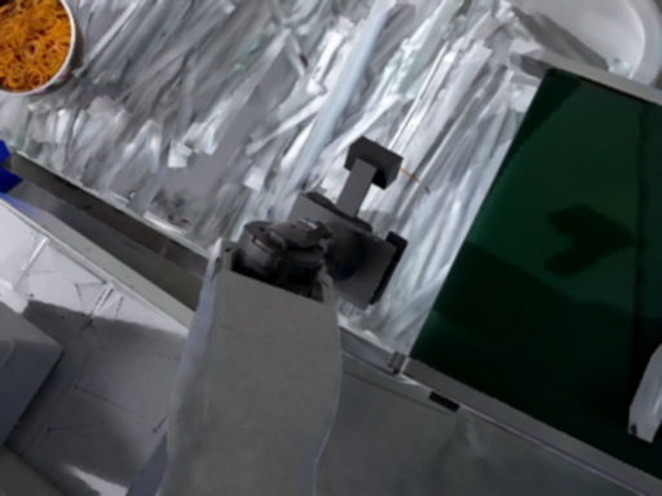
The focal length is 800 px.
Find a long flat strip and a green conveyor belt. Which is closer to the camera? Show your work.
Long flat strip: pixel (349, 76), depth: about 92.8 cm
Green conveyor belt: pixel (530, 320), depth: about 76.3 cm
Comparison: 76.3 < 92.8
Closer: green conveyor belt
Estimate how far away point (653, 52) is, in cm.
83.1
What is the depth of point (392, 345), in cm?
88.0
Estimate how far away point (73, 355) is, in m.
1.106
